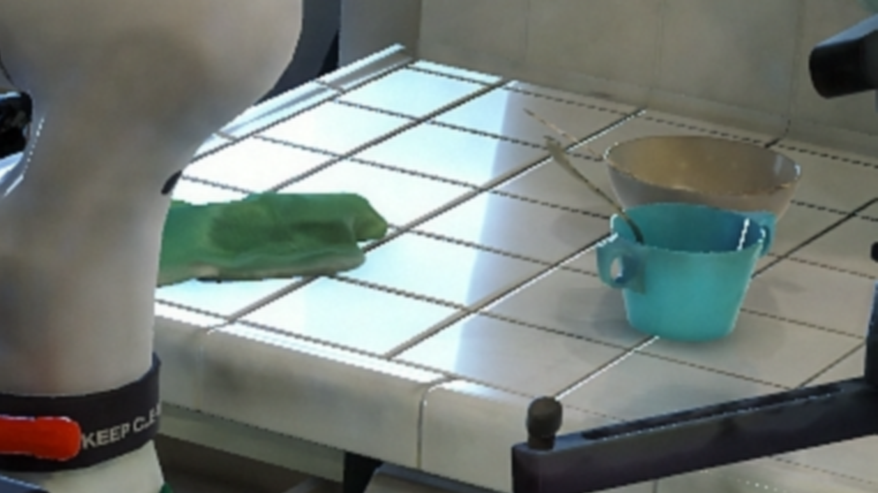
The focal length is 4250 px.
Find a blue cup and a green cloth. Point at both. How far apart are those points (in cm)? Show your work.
Blue cup: pixel (708, 275), depth ≈ 263.0 cm
Green cloth: pixel (243, 229), depth ≈ 276.7 cm
Offset across the image ≈ 29.2 cm
Depth offset = 276.7 - 263.0 = 13.7 cm
Straight-line distance = sqrt(offset across the image^2 + depth offset^2) = sqrt(29.2^2 + 13.7^2) = 32.3 cm
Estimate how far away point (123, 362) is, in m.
2.085
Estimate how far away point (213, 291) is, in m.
2.708
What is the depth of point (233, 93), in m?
1.992
